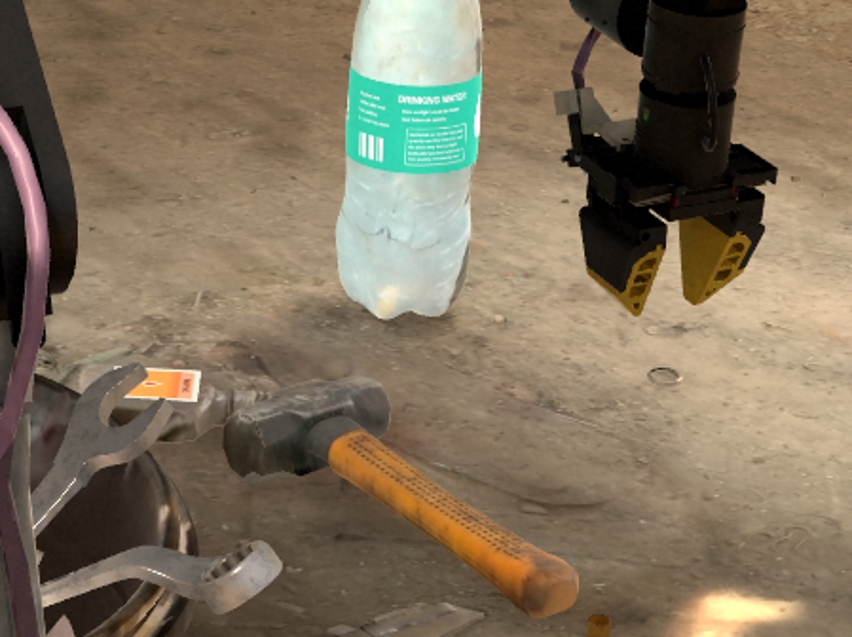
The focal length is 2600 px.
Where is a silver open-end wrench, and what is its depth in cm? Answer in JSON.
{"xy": [93, 433], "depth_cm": 119.7}
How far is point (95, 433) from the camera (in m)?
1.20
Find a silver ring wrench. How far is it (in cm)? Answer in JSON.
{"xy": [164, 565], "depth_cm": 108.2}
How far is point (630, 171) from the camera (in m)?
1.54
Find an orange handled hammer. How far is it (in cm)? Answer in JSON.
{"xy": [340, 442], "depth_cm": 145.8}
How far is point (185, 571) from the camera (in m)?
1.08
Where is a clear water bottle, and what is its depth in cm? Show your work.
Location: (412, 198)
Edge pixels: (345, 152), (475, 163)
Span in the image = √((475 - 345)² + (163 - 152)²) = 130 px
Actual span ≈ 8.3 cm
Depth = focal length · actual span / span in the image = 2600 · 8.3 / 130 = 166.0 cm
